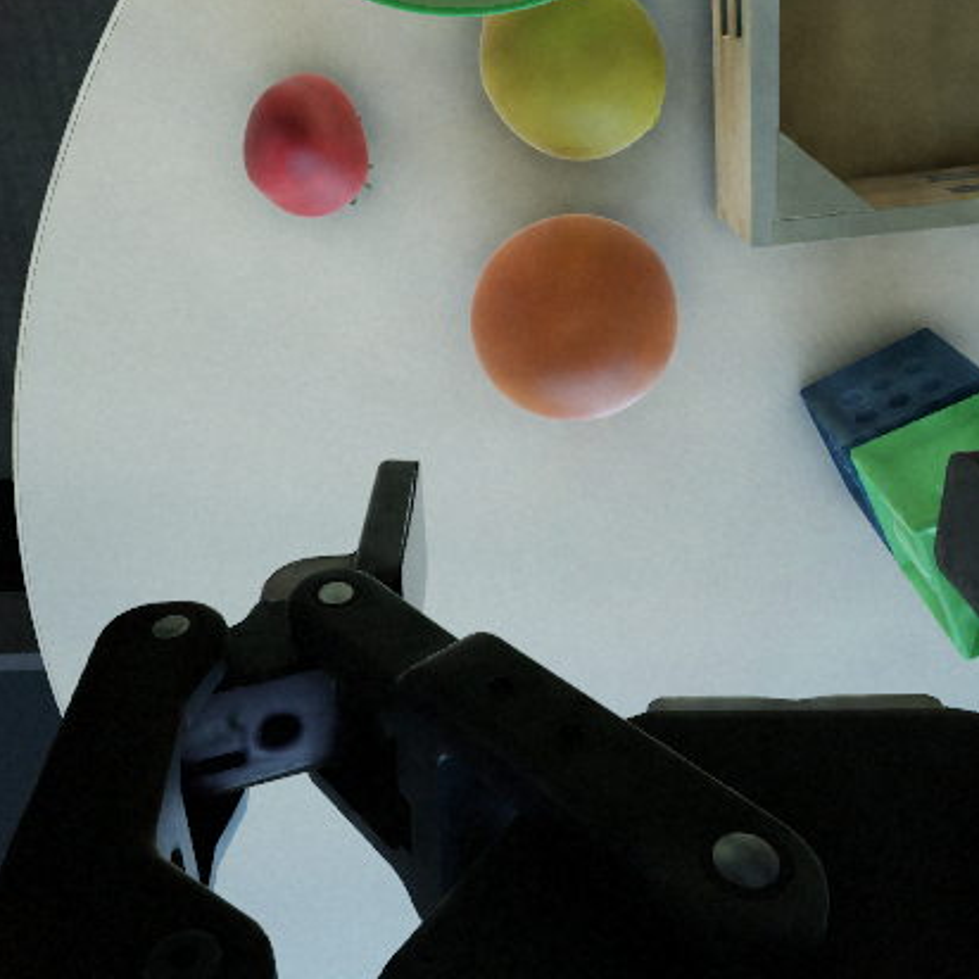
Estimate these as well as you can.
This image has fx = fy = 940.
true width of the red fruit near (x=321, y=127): 4.0 cm.
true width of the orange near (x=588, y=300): 6.9 cm.
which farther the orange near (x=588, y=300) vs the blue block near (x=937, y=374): The blue block.
